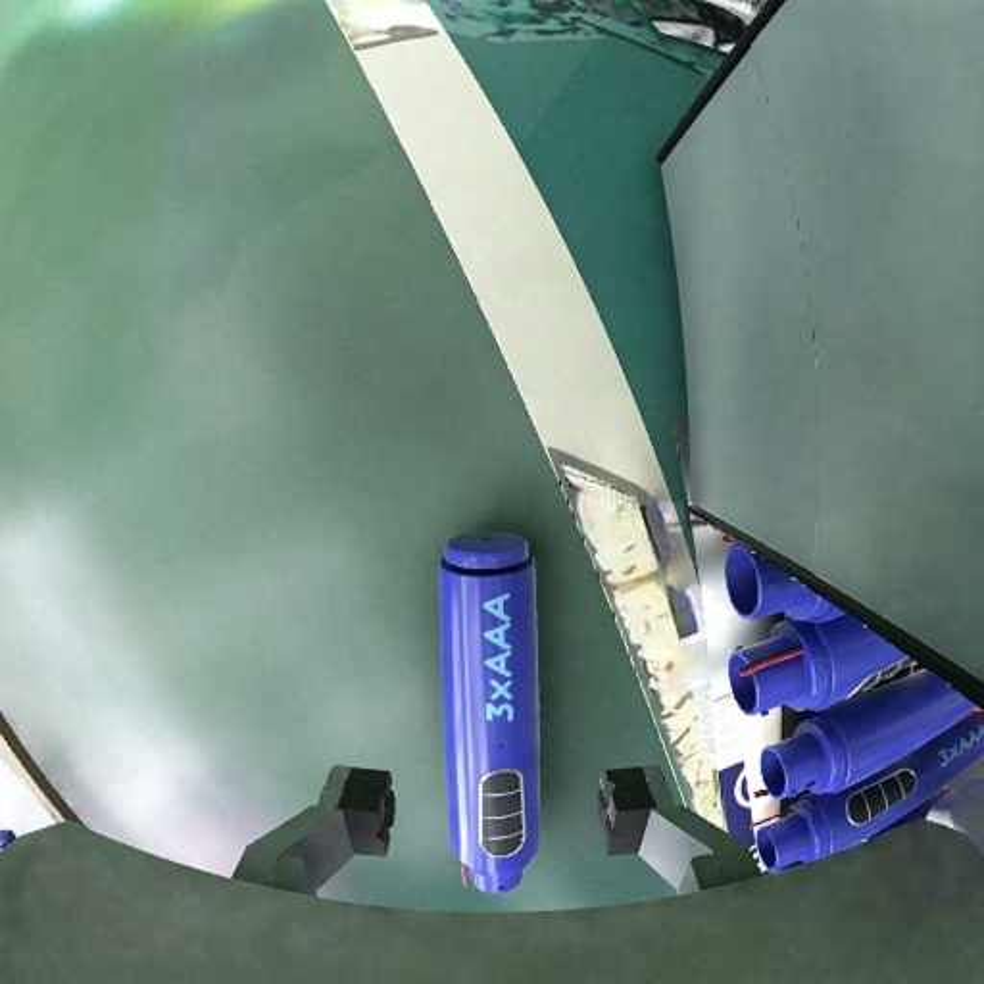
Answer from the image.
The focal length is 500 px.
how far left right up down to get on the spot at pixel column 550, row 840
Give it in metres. right 0.029 meters, down 0.125 meters
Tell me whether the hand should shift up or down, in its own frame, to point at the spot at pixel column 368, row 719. down
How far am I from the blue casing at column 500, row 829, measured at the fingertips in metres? 0.076 meters
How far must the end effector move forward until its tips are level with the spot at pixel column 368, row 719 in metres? 0.079 meters
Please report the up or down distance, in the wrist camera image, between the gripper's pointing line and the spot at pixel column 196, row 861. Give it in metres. down 0.191 meters
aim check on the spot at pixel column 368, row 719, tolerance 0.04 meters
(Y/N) N
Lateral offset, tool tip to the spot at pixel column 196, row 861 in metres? left 0.198 meters
